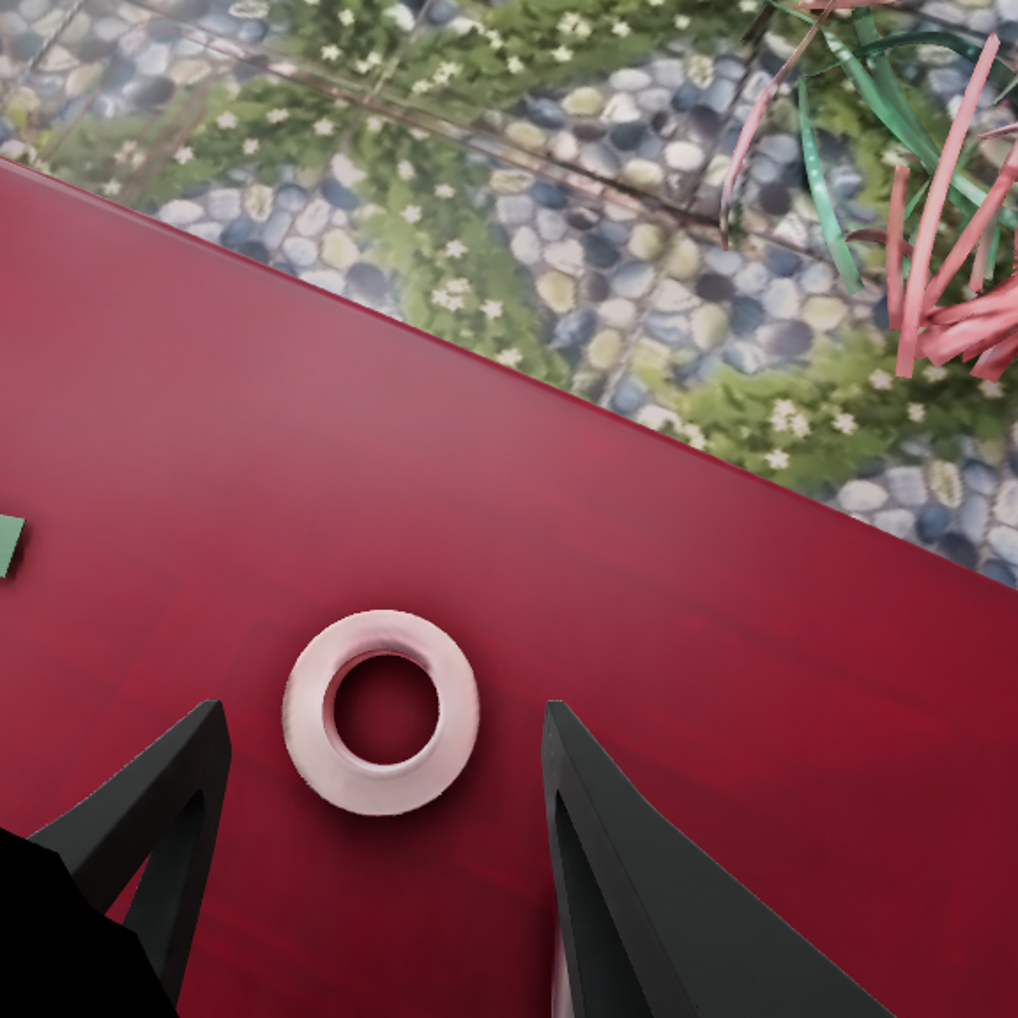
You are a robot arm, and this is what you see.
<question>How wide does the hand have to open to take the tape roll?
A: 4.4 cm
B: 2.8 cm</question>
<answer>A</answer>
